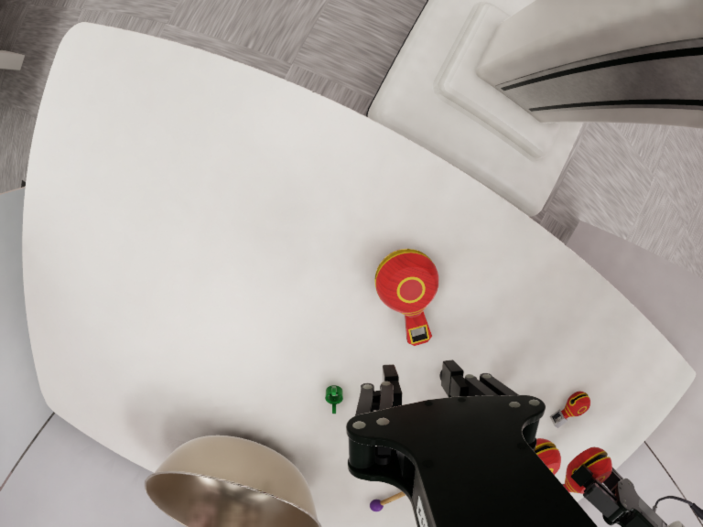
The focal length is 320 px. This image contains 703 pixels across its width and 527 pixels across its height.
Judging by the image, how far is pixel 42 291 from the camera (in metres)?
0.262

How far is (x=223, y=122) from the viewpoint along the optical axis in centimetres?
21.6

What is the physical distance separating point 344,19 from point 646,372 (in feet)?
3.742

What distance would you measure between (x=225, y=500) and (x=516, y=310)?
0.474 metres

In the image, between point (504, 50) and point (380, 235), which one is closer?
point (380, 235)

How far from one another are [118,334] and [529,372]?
18.53 inches

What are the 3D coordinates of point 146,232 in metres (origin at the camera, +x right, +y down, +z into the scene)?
(-0.184, -0.028, 0.244)

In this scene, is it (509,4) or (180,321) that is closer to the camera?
(180,321)

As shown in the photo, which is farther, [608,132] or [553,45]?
[608,132]

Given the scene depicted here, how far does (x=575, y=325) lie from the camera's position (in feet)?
0.966

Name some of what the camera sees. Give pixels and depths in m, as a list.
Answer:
- smallest block (572,404): 0.322 m

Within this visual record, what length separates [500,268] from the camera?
0.266m

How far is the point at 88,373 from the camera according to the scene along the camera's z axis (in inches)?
12.04

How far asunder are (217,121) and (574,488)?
0.490m

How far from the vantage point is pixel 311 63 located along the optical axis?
0.820 metres

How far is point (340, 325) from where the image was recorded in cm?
28.1

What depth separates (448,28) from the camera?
53.3 centimetres

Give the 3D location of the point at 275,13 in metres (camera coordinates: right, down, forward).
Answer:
(-0.237, -0.775, 0.751)
